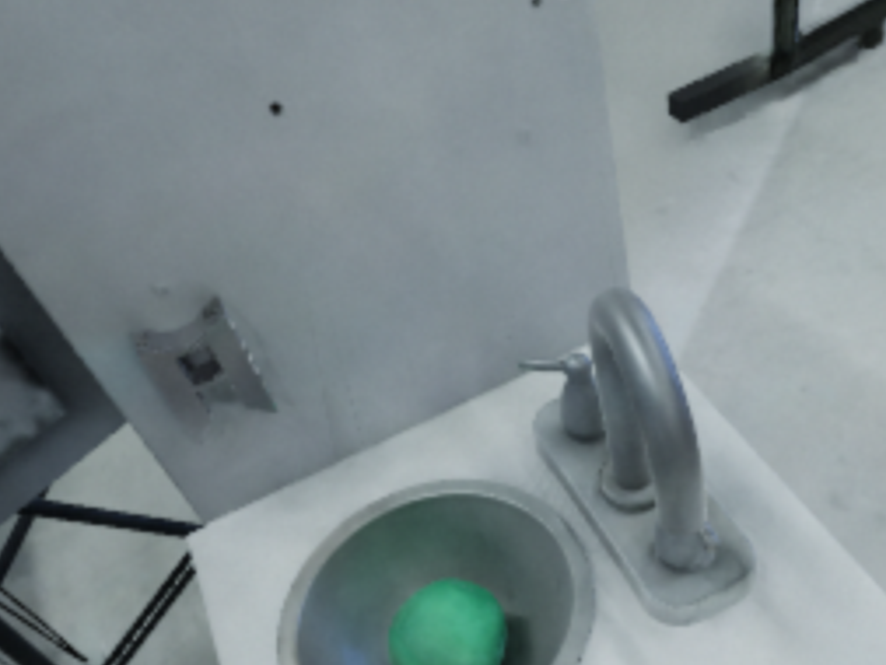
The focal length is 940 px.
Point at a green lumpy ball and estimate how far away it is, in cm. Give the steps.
Pixel: (464, 624)
Opposite edges: (388, 642), (504, 642)
Apparent span = 504 - 388 = 116 px
True span ≈ 6.0 cm
Depth = focal length * true span / apparent span = 940 * 6.0 / 116 = 48.6 cm
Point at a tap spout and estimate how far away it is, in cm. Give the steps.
Pixel: (618, 341)
Opposite edges: (621, 287), (671, 534)
Apparent span = sqrt((671 - 621)^2 + (534 - 287)^2) = 252 px
True span ≈ 9.8 cm
Depth = focal length * true span / apparent span = 940 * 9.8 / 252 = 36.6 cm
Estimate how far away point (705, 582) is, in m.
0.44
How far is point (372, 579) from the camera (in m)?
0.54
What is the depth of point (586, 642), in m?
0.45
